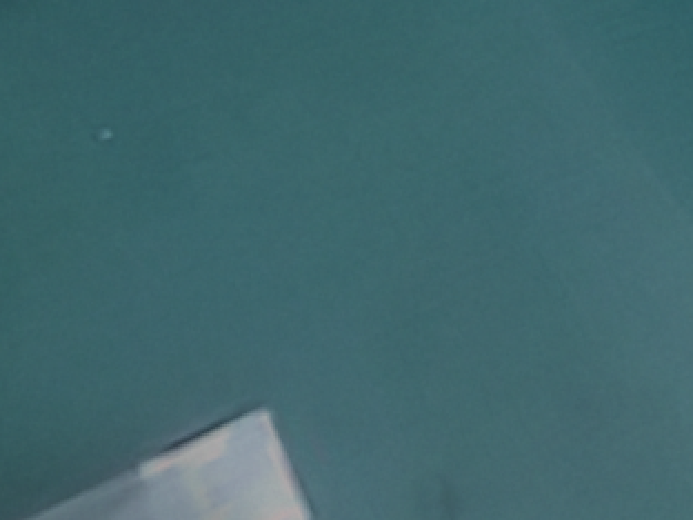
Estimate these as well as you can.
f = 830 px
<question>Depth of the surface at column 272, row 32 from the viewer (centimetres)? Digits only.</question>
<answer>16.3</answer>
<question>Estimate the distance that separates the surface at column 571, row 176 and the surface at column 278, row 450. Answer in centimetres. Digits only.</question>
<answer>7.5</answer>
<question>How far away from the viewer does the surface at column 407, row 21 sit (centimetres)? Digits only.</question>
<answer>16.7</answer>
<question>i need the depth for the surface at column 571, row 176
Answer in centimetres. Digits only.</question>
<answer>15.9</answer>
<question>What depth would a depth sensor at the camera report for the surface at column 471, row 150 (centimetres)? Digits only.</question>
<answer>15.9</answer>
